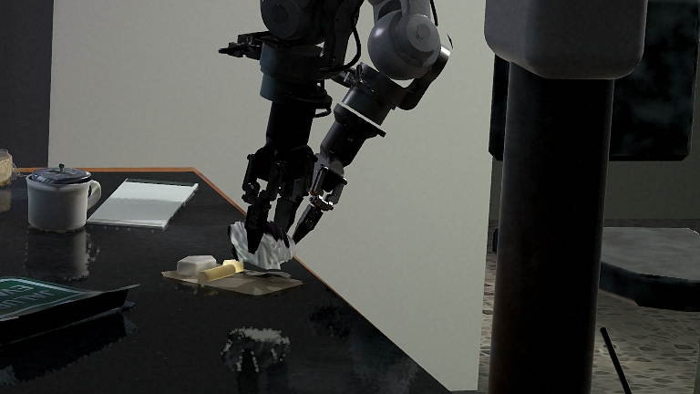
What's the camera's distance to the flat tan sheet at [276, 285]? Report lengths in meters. 3.31 meters
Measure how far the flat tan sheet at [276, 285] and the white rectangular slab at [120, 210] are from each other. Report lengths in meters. 0.43 meters
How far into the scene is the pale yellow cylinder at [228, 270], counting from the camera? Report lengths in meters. 3.33 meters
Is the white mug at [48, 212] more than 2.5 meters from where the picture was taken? yes
